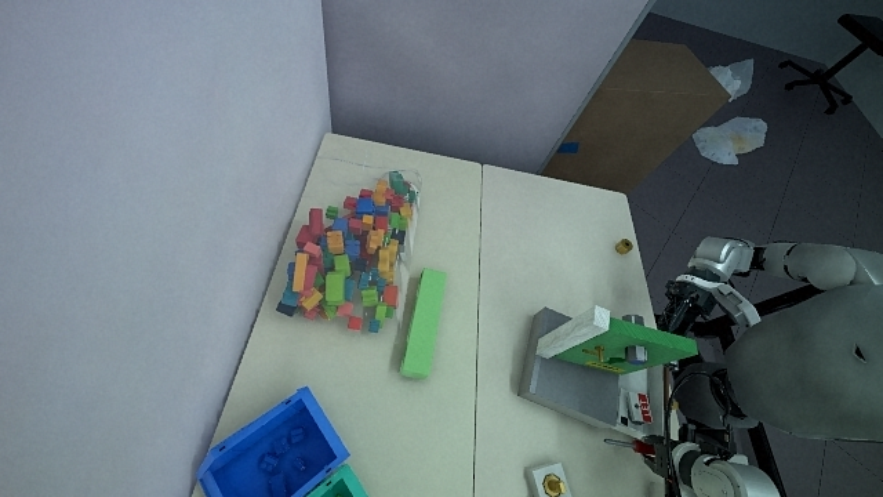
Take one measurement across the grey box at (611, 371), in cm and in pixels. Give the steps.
True span: about 26.2 cm
Edges: (528, 342), (668, 392)
Span in pixels = sqrt((668 - 528)^2 + (392 - 342)^2) = 149 px
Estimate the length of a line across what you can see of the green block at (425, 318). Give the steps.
True span: about 18.7 cm
Edges: (413, 378), (435, 270)
Span in pixels = sqrt((435 - 413)^2 + (378 - 270)^2) = 110 px
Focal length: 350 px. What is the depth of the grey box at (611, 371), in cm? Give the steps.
Distance from the camera = focal length * true span / span in pixels = 350 * 26.2 / 149 = 61.5 cm
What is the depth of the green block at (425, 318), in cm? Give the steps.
Distance from the camera = focal length * true span / span in pixels = 350 * 18.7 / 110 = 59.5 cm
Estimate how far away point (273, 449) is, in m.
0.503
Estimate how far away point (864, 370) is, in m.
0.473
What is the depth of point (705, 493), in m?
0.405
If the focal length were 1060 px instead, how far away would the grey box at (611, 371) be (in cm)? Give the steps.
Distance from the camera = focal length * true span / span in pixels = 1060 * 26.2 / 149 = 186.4 cm
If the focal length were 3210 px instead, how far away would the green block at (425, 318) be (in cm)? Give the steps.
Distance from the camera = focal length * true span / span in pixels = 3210 * 18.7 / 110 = 545.7 cm
